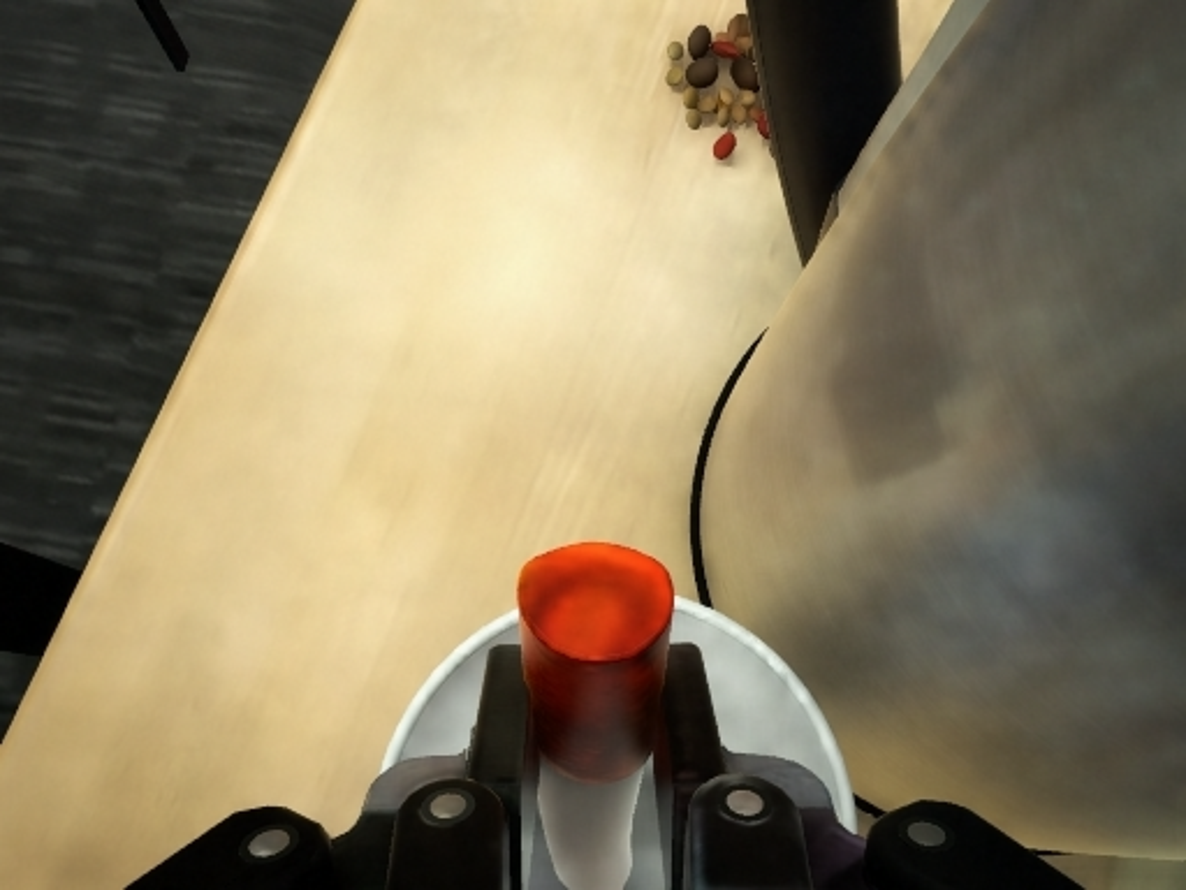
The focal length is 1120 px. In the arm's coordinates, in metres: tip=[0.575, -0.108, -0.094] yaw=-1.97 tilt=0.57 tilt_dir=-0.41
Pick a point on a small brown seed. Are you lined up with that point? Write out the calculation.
Small brown seed: pixel (689, 100)
Spot straight below the gripper: (594, 700)
Offset right in the image ≈ 0.027 m
Offset up in the image ≈ 0.169 m
Image right, in the arm's axes = (cos(yaw), sin(yaw)) = (cos(-1.97), sin(-1.97)) = (-0.389, -0.921)
Image up, in the arm's axes = (-sin(yaw), cos(yaw)) = (0.921, -0.389)
Move = offset right × image right + offset up × image up = 0.027 × (-0.389, -0.921) + 0.169 × (0.921, -0.389) = (0.145, -0.091) m
New position = tip + move = (0.575, -0.108) + (0.145, -0.091) = (0.720, -0.199) m
Distance to move = √(0.145² + (-0.091)²) = 0.171 m
Lined up (within 0.02 m)? 0.171 ≥ 0.02, so no
